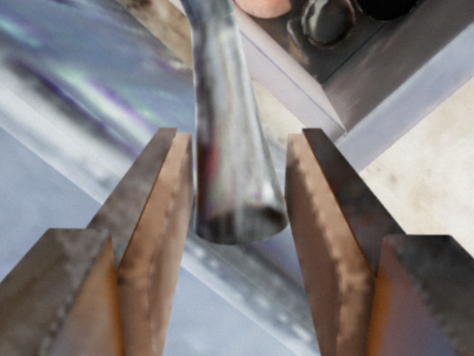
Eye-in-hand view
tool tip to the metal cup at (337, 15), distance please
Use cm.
22.0

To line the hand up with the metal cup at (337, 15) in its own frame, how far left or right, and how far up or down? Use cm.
right by 6.5, up by 2.0

